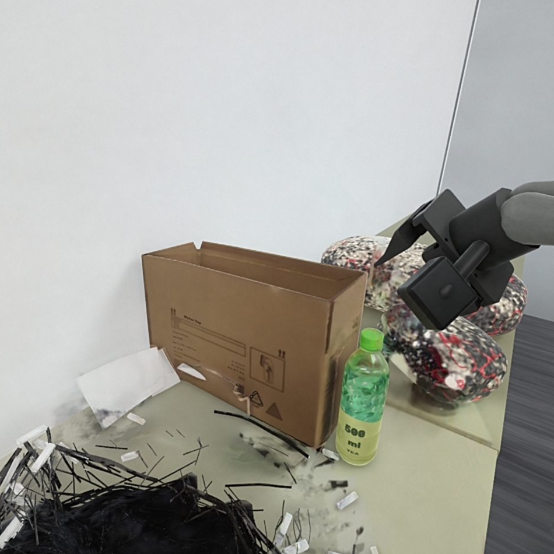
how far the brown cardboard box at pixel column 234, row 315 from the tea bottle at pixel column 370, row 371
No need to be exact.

9 inches

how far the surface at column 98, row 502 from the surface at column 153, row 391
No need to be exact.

11 inches

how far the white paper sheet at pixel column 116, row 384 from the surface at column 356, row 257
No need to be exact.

26 inches

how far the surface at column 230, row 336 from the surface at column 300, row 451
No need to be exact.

8 inches

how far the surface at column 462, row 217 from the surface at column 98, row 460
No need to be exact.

18 inches

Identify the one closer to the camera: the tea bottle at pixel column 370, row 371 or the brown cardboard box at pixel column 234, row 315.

the tea bottle

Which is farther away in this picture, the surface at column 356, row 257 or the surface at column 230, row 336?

the surface at column 356, row 257

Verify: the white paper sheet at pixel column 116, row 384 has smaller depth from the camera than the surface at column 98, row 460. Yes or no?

no

